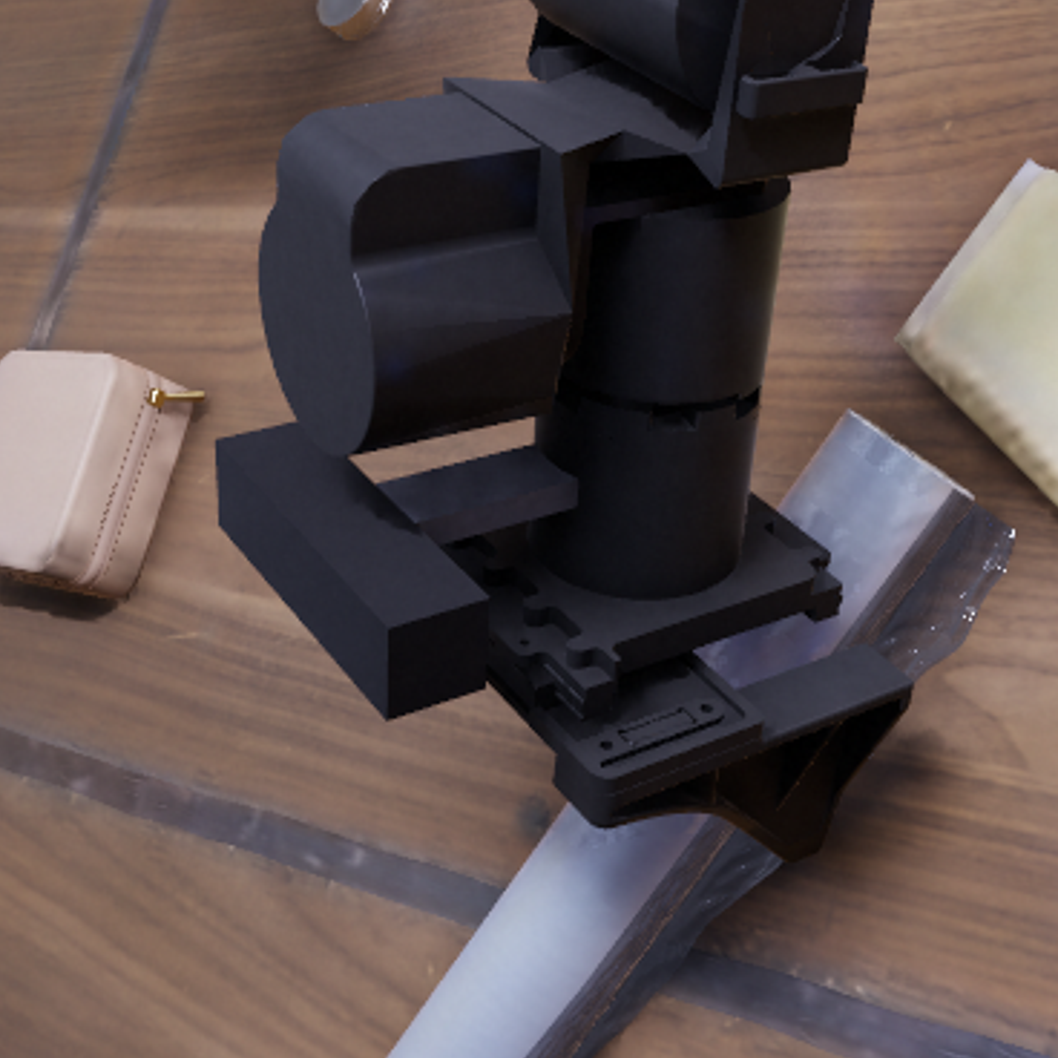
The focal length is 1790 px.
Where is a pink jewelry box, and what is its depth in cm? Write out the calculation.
Position in the image: (44, 452)
Opposite edges: (27, 583), (110, 354)
Size in the image = √((110 - 27)² + (583 - 354)²) = 244 px
Real size ≈ 10.8 cm
Distance = focal length × real size / size in the image = 1790 × 10.8 / 244 = 79.2 cm
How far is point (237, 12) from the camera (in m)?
0.886
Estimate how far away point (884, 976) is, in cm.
50.6
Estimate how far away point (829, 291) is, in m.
0.597
